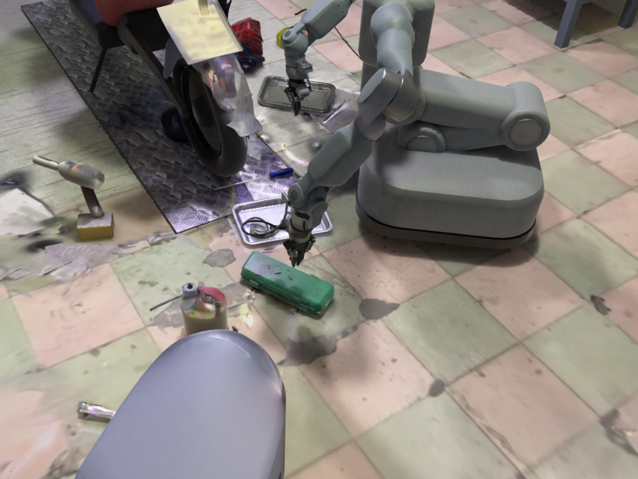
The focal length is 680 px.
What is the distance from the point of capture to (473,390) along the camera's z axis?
1.87m

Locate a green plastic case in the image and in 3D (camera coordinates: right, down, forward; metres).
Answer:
(255, 273), at (-0.193, 0.104, 2.073)

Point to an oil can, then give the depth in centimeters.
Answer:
(200, 312), 177.6 centimeters

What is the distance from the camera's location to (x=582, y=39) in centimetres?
348.9

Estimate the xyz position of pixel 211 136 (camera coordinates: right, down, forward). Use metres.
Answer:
(-0.378, -0.363, 2.393)

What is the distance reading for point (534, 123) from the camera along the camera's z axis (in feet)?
6.91

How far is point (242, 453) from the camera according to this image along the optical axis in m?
1.39

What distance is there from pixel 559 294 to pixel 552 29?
1.94 metres

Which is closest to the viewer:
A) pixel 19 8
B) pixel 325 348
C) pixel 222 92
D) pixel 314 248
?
pixel 325 348

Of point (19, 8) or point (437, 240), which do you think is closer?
point (437, 240)

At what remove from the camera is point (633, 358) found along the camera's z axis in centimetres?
198.7

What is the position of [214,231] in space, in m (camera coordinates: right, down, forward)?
(-0.352, -0.026, 2.281)

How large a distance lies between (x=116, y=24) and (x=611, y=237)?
6.564 ft

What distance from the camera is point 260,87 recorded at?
2973 mm

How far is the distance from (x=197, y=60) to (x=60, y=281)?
0.79 metres

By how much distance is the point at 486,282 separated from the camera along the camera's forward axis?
218.0 centimetres

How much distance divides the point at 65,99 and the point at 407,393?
74.68 inches

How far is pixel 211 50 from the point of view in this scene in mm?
1979

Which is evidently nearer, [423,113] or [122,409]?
[122,409]
